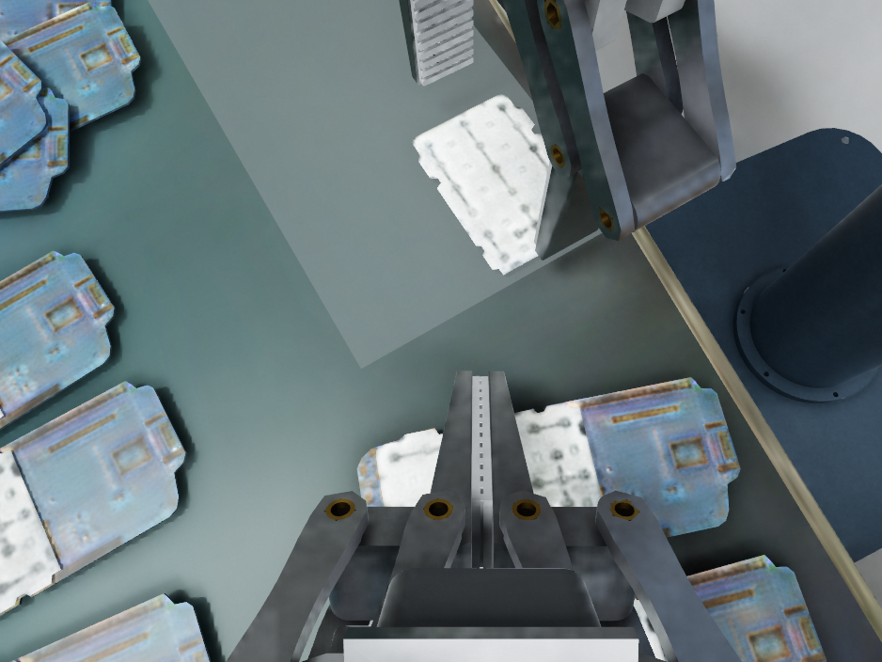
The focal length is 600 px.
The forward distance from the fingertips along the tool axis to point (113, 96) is 110 millimeters.
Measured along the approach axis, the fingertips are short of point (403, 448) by 5 millimeters.
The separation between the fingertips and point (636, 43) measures 105 millimeters.
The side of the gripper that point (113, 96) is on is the left.
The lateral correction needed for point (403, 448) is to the left.
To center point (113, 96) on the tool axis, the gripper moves 146 millimeters left and 75 millimeters up.
